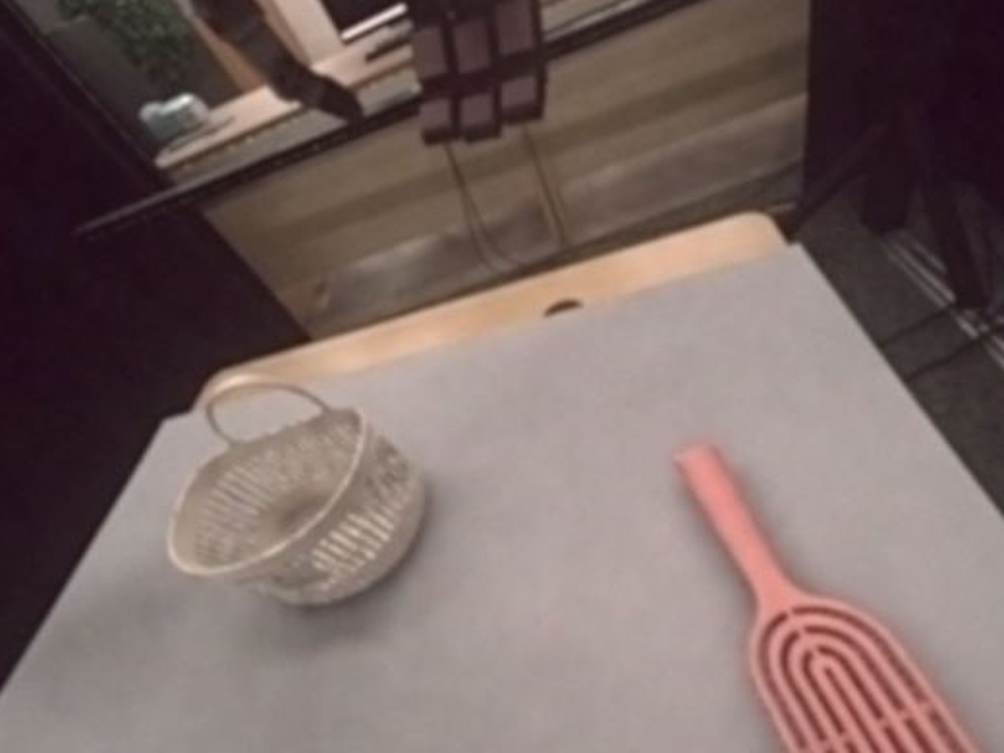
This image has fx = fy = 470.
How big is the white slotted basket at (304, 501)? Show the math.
Physical size ~ 18.2 cm
Opposite edges: (201, 465), (416, 530)
Apparent size = sqrt((416 - 201)**2 + (530 - 465)**2) = 225 px
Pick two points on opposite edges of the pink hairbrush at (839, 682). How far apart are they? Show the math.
Physical size ~ 7.2 cm
Opposite edges: (776, 728), (897, 641)
Apparent size = sqrt((897 - 776)**2 + (728 - 641)**2) = 149 px
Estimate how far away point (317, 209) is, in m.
1.568
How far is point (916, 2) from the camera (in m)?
0.918
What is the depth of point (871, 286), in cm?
122.9
